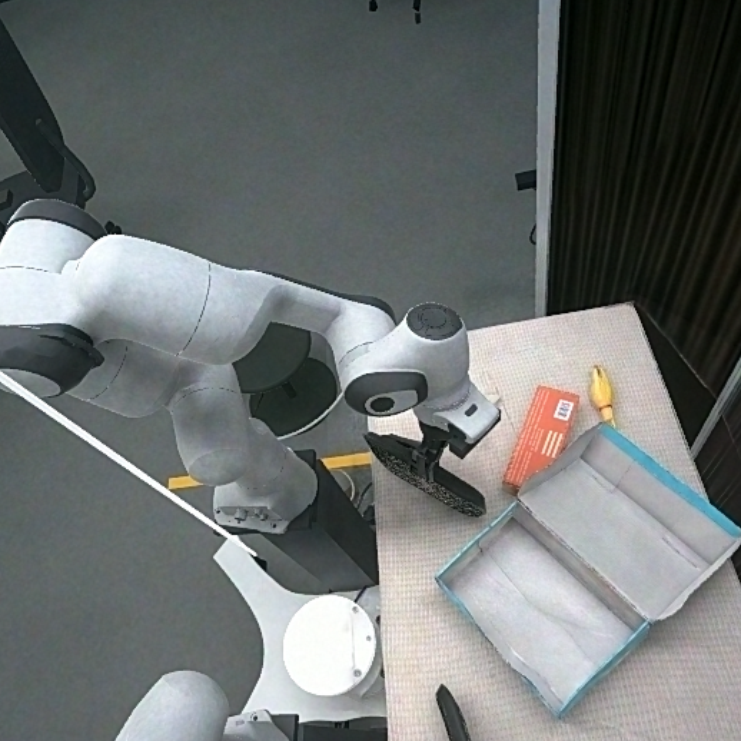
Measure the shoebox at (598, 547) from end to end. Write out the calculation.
Actual size ≈ 42.4 cm
Opposite edges: (492, 646), (675, 477)
Size in the image = √((675 − 492)² + (646 − 477)²) = 249 px
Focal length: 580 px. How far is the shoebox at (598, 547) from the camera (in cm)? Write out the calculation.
Distance = focal length × actual size ÷ size in the image = 580 × 42.4 ÷ 249 = 98.8 cm
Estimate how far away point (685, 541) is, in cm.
99.6
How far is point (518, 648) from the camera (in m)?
0.973
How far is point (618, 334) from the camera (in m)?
1.228
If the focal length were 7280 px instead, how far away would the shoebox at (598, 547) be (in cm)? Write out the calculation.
Distance = focal length × actual size ÷ size in the image = 7280 × 42.4 ÷ 249 = 1239.6 cm
